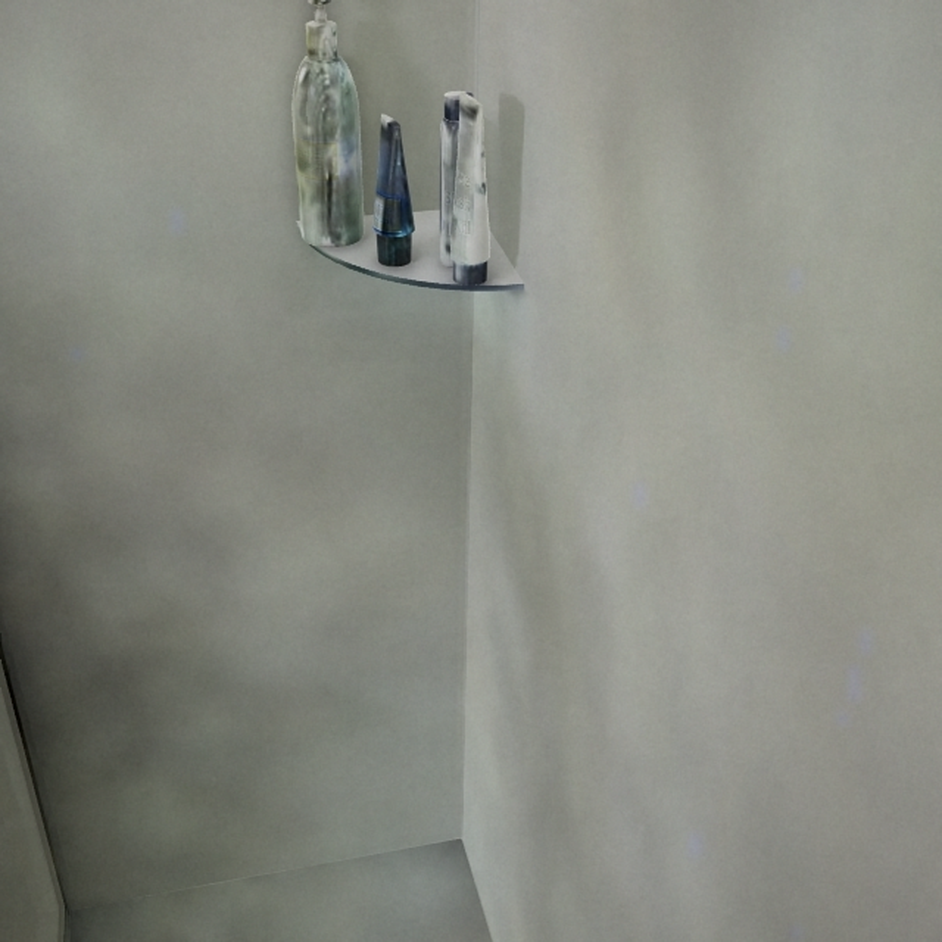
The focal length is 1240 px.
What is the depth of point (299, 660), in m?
1.95
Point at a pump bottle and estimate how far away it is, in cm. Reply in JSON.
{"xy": [321, 167], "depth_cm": 143.0}
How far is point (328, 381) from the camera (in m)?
1.69
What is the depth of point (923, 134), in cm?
63.4
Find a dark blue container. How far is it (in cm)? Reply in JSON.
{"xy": [393, 253], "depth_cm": 143.3}
